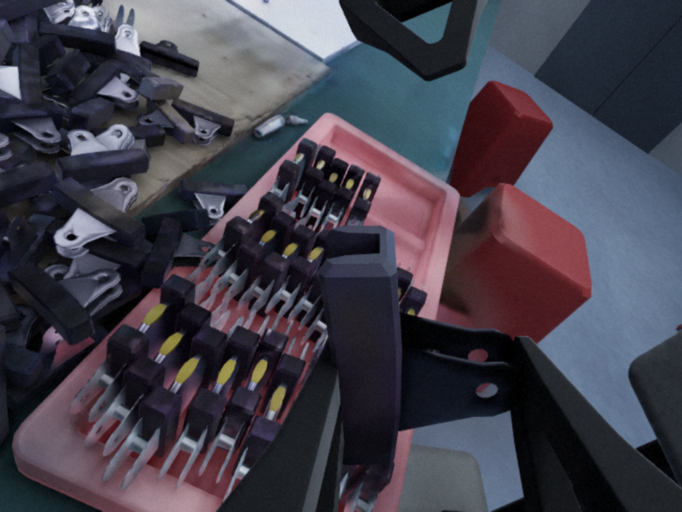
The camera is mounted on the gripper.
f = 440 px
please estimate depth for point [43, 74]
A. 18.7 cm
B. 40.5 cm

B. 40.5 cm

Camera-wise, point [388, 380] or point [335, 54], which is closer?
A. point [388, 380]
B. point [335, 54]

A. point [388, 380]

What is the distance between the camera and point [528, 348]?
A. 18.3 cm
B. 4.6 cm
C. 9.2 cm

C. 9.2 cm

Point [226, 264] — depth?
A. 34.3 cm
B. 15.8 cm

A. 34.3 cm

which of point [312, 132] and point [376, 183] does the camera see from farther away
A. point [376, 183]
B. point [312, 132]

B. point [312, 132]

